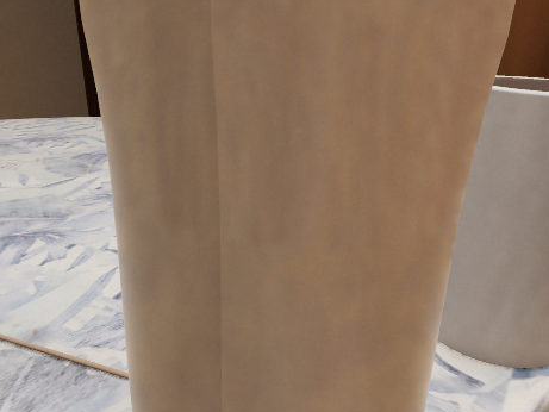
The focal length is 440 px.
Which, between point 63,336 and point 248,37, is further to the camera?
point 63,336

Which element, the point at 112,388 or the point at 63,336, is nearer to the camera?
the point at 112,388

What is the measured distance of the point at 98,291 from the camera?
30.0cm

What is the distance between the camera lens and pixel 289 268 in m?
0.048

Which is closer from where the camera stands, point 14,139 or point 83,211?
point 83,211

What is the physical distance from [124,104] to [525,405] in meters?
0.247

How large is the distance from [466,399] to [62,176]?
475 millimetres

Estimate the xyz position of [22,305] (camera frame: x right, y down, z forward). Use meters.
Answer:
(-0.161, 0.064, 0.283)

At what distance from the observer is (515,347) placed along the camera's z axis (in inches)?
9.21

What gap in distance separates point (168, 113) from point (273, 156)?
12 millimetres

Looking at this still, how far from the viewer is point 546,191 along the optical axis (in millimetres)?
201

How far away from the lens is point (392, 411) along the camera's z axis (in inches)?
2.42

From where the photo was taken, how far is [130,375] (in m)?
0.072

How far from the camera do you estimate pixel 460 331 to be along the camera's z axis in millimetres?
246

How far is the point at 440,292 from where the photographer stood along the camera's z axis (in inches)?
2.41

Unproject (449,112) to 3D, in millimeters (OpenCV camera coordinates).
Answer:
(19, -10, 46)
